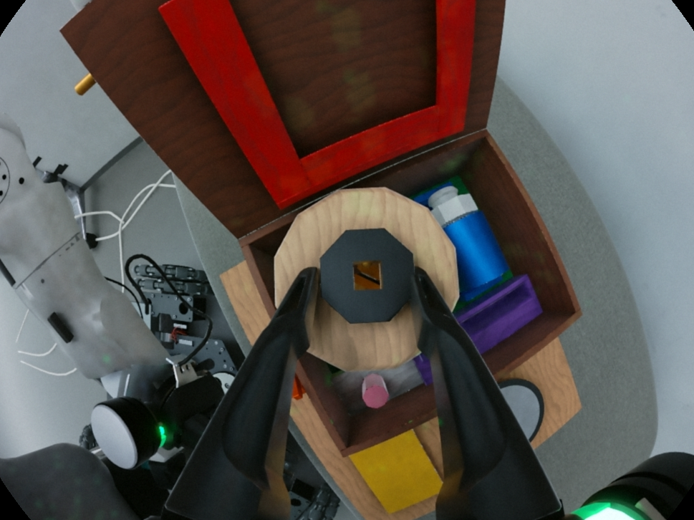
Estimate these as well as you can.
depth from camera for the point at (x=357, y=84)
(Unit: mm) 80
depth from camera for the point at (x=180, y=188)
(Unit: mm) 351
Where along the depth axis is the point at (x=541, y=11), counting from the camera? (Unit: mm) 279
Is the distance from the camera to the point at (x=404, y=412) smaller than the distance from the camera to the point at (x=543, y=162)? Yes.
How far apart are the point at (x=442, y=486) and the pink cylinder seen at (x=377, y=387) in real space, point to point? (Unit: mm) 72
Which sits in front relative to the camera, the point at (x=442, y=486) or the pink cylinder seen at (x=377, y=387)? point at (x=442, y=486)
